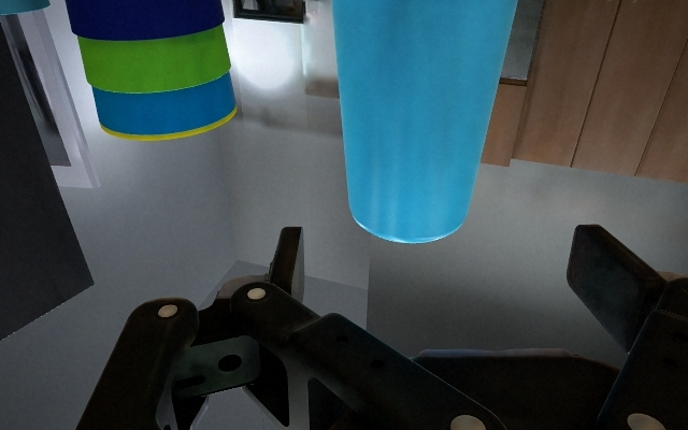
What two moves in the plane at right angles to the fingers would put the TCP in line with the blue cup located at x=140, y=125?
a: 15.2 centimetres to the right; 0.8 centimetres up
b: 15.2 centimetres to the left; 0.8 centimetres up
b: 15.2 centimetres to the left; 0.8 centimetres up
how far left right up down to get on the spot at x=133, y=128
a: 15.6 centimetres to the left; 0.6 centimetres up
b: 15.6 centimetres to the right; 0.6 centimetres up
a: 15.6 centimetres to the left; 0.6 centimetres up
Distance and direction, both horizontal and vertical, from the gripper's aim to the light blue cup located at x=430, y=98?
a: 0.0 centimetres to the left; 4.4 centimetres up
b: 0.0 centimetres to the left; 4.4 centimetres down
a: 0.0 centimetres to the left; 4.4 centimetres up
Tell me the horizontal and vertical moves to align the end effector with the spot at x=452, y=80.
a: 0.6 centimetres to the right; 5.0 centimetres up
b: 0.6 centimetres to the right; 5.0 centimetres down
a: 0.6 centimetres to the right; 5.0 centimetres up
